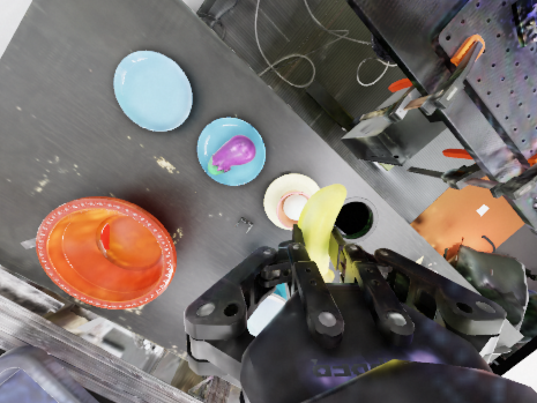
the bar clamp at 515,193 distance along gripper axis = 10.2 centimeters
TCP to the blue saucer at 164,90 along tool axis = 14.0 centimeters
the red bowl at 97,244 ahead of fingertips along the tool axis = 13.7 centimeters
Image-frame vertical shift to point the jaws at the blue saucer at 164,90 = up
